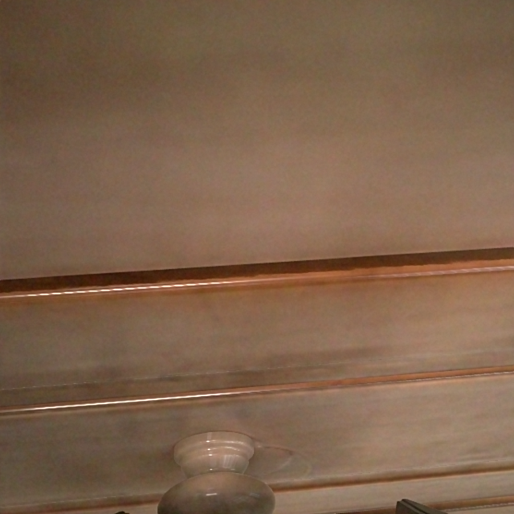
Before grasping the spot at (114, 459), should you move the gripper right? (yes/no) No.
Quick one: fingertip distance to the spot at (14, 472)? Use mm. 66 millimeters.
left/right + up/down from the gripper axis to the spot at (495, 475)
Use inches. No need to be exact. Right 3 inches / down 1 inch.
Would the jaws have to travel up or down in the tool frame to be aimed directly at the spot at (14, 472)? Up.
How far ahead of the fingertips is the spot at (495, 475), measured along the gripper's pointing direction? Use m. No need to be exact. 0.03 meters.
